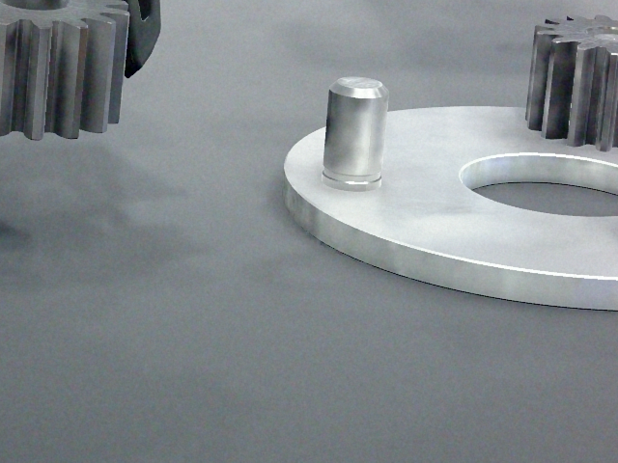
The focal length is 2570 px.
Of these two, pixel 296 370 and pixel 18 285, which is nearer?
pixel 296 370

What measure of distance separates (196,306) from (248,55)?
0.217 metres

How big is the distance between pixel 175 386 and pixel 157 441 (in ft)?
0.092

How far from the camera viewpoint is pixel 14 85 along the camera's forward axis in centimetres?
54.6

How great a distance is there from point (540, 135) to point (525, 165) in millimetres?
19

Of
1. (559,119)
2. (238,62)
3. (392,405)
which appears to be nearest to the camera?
(392,405)

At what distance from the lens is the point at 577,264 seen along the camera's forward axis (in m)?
0.575

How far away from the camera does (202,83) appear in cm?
72.7

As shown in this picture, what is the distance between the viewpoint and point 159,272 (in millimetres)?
573

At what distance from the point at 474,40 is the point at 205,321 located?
0.901ft

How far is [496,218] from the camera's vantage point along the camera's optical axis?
23.73 inches

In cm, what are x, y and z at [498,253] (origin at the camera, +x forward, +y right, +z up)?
(57.9, 4.3, -0.5)

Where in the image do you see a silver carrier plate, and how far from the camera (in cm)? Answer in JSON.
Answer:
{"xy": [440, 233], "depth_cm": 58.9}

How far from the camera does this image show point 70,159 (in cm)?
64.9

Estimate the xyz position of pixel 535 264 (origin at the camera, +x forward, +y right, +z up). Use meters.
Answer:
(0.573, 0.050, -0.007)

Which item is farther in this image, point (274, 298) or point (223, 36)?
point (223, 36)

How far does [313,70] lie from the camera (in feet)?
2.457

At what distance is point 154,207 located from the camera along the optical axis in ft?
2.024
